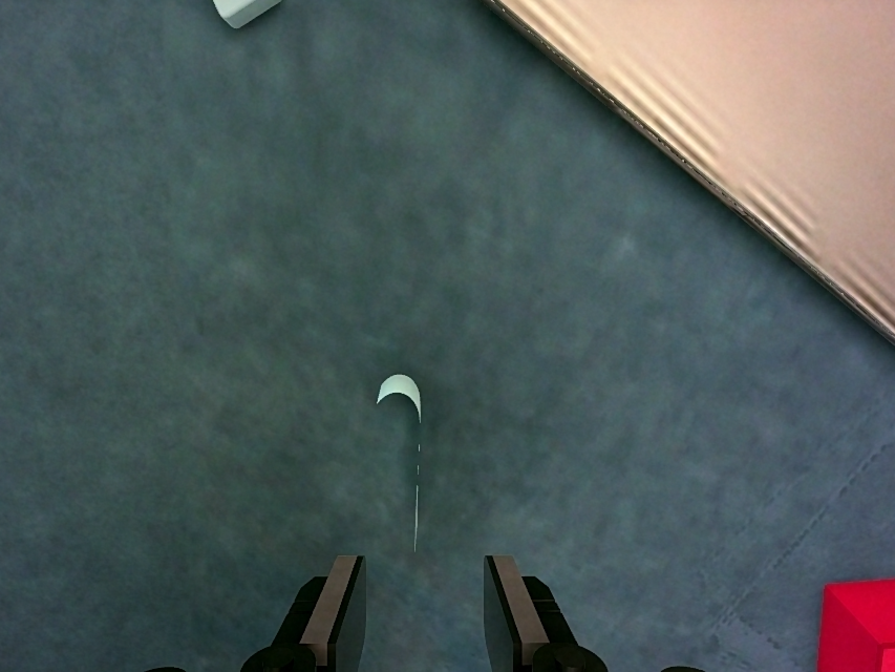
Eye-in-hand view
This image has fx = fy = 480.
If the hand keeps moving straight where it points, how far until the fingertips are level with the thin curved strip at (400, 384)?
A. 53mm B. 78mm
A.
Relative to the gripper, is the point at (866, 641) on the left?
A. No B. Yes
A.
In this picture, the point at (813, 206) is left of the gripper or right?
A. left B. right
B.
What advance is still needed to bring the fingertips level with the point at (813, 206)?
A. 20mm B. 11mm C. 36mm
C.
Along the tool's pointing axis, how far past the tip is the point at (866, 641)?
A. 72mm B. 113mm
A.
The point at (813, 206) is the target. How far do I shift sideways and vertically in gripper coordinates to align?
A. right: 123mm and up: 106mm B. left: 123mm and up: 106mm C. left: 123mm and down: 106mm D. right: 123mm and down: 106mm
A.
